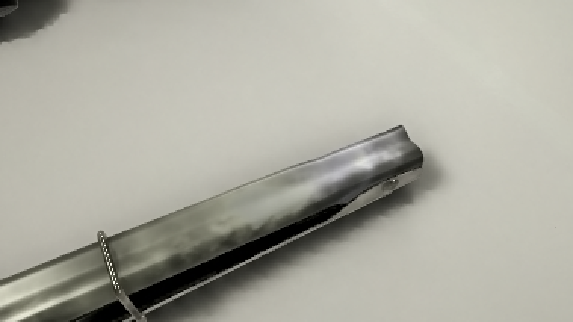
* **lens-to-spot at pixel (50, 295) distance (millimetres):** 112
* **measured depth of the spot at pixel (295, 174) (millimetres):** 130
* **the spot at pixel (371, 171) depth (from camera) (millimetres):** 130
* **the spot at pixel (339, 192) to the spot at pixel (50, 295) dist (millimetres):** 78
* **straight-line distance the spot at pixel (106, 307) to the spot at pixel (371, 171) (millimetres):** 89
